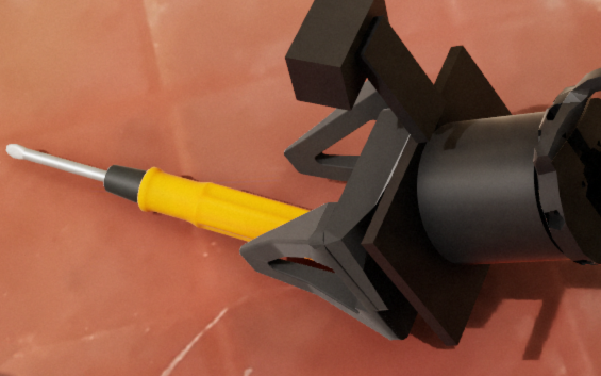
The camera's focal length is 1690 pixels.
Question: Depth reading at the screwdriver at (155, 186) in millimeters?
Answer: The screwdriver at (155, 186) sits about 753 mm away.

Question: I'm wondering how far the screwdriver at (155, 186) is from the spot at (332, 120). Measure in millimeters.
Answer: The distance is about 91 mm.

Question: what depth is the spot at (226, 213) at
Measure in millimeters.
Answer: Estimated at 743 mm.

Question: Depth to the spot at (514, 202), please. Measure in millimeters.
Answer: 625 mm, roughly.

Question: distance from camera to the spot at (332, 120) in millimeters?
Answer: Close to 716 mm.

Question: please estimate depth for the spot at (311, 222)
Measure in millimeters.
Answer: 666 mm from the camera.

